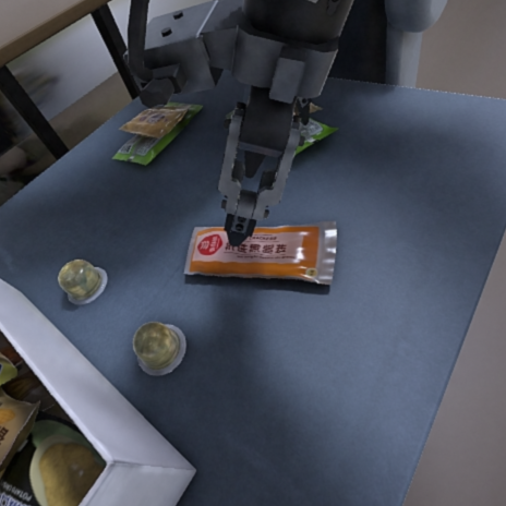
Before I do anything, I need to know how wide the jelly cup at x=152, y=348 is. Reply in plain English.
In reality, the jelly cup at x=152, y=348 is 0.047 m wide.
Can you tell how far the jelly cup at x=152, y=348 is from the camera? Reply in plain English.
Looking through the camera, the jelly cup at x=152, y=348 is about 0.268 m away.
Between the orange snack pack at x=300, y=260 and the golden brown cracker pack at x=154, y=127, how far is it? Reply in plain English.
Measured in 3D, the distance from the golden brown cracker pack at x=154, y=127 to the orange snack pack at x=300, y=260 is 0.310 m.
how far away is the orange snack pack at x=300, y=260 from the camera in this shot
Reply in plain English.
The orange snack pack at x=300, y=260 appears at a camera distance of 0.306 m.
Find the distance between the golden brown cracker pack at x=154, y=127 and the camera. Reply in plain English.
The camera depth at the golden brown cracker pack at x=154, y=127 is 0.477 m.
